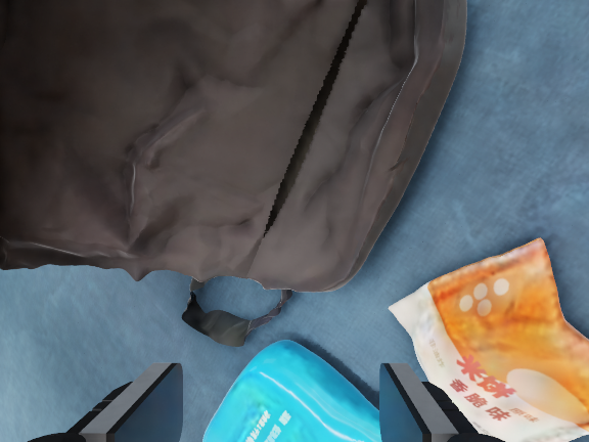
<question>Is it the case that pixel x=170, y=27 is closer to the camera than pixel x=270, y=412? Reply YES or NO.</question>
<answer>YES.</answer>
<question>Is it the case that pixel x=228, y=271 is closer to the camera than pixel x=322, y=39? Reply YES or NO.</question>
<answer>NO.</answer>
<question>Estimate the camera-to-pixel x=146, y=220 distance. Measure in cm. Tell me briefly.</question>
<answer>The depth is 27.6 cm.</answer>
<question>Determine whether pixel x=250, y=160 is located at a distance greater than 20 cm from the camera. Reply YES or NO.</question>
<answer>YES.</answer>
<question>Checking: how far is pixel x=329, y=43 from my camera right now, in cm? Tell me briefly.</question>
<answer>Depth: 25.4 cm.</answer>
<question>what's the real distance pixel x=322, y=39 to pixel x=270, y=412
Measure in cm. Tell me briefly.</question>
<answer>Roughly 26.5 cm.</answer>
